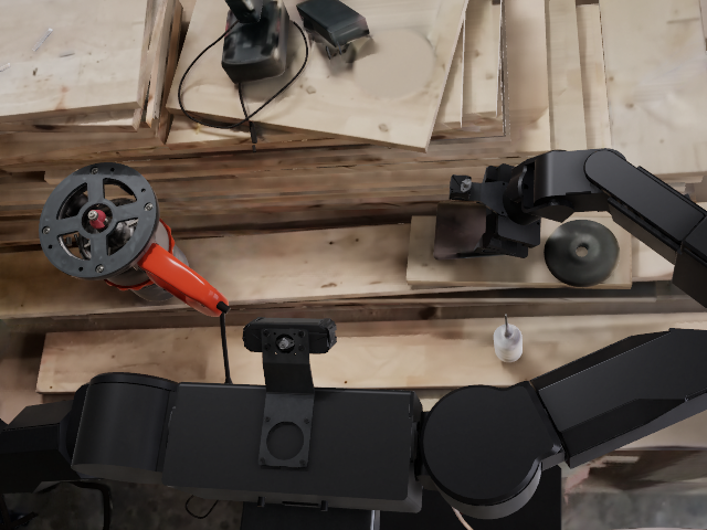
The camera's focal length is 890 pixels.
Question: Pick the farther one: the stacked plank @ (x=119, y=122) or the spot at pixel (x=405, y=523).
1. the stacked plank @ (x=119, y=122)
2. the spot at pixel (x=405, y=523)
Answer: 2. the spot at pixel (x=405, y=523)

Question: Depth to the grinding disc @ (x=565, y=262), please.
1. 64 cm
2. 124 cm
Answer: 2. 124 cm

Question: camera to the spot at pixel (x=621, y=192) longer than camera to the white plastic bottle @ (x=504, y=340)?
1. No
2. Yes
Answer: 1. No

Question: Depth reading at the spot at pixel (x=366, y=281)?
1. 132 cm
2. 88 cm
Answer: 1. 132 cm

